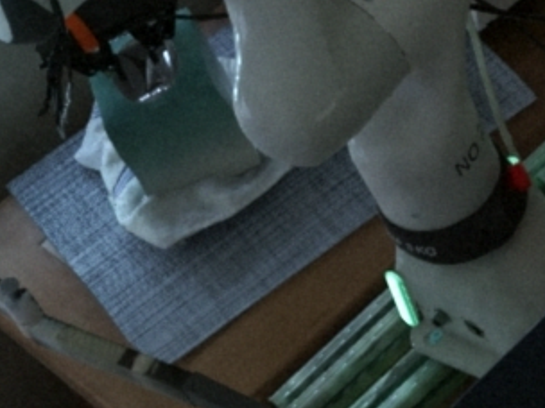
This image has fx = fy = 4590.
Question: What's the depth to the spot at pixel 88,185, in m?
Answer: 4.48 metres

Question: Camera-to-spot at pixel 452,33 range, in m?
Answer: 3.78 metres

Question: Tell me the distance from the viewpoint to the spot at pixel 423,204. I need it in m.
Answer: 3.86 metres

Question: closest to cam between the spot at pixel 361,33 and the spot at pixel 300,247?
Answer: the spot at pixel 361,33

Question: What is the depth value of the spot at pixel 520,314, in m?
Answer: 3.89 metres

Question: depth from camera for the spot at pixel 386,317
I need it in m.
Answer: 4.05 metres

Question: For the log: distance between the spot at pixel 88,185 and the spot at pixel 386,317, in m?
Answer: 0.53 metres

